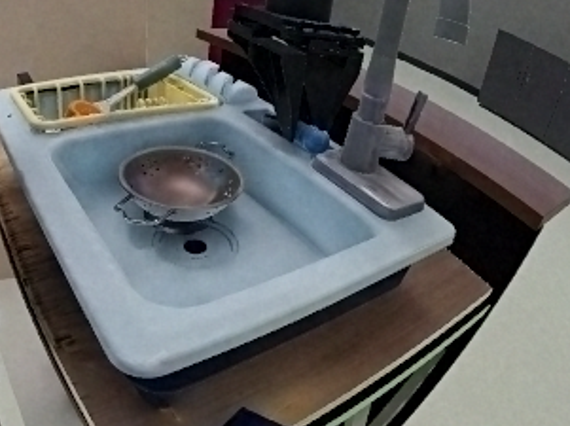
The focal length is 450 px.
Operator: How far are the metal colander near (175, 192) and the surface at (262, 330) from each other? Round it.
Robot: 20 cm
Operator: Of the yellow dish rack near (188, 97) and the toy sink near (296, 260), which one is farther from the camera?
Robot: The yellow dish rack
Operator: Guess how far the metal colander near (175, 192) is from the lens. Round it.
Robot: 37 cm
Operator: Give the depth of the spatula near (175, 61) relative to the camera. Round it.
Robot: 46 cm
